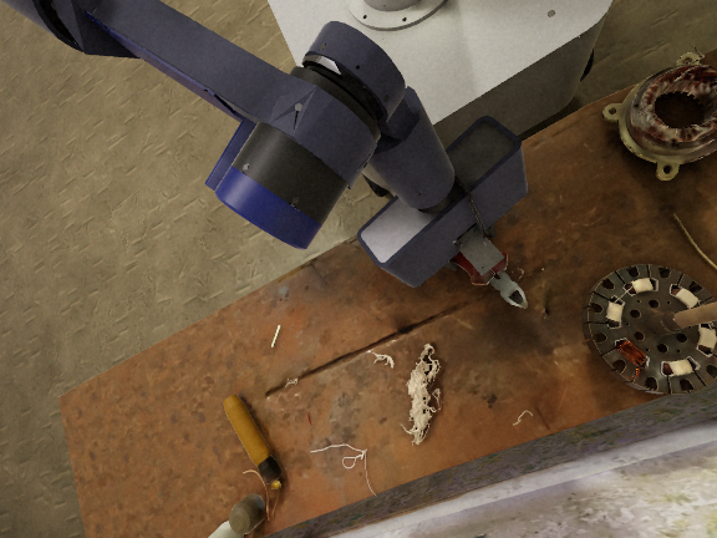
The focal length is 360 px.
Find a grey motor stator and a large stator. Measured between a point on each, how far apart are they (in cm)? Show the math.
Grey motor stator: at (644, 336), depth ~ 36.0 cm
Large stator: at (691, 141), depth ~ 36.9 cm
Offset in the image plane ~ 20.7 cm
Depth offset = 36.9 - 36.0 = 0.9 cm
Straight-line distance = sqrt(offset in the image plane**2 + depth offset**2) = sqrt(20.7**2 + 0.9**2) = 20.7 cm
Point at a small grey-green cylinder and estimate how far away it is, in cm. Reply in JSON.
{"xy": [247, 511], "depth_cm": 48.5}
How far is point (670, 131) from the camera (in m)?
0.37
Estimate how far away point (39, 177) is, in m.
1.54
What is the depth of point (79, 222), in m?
1.43
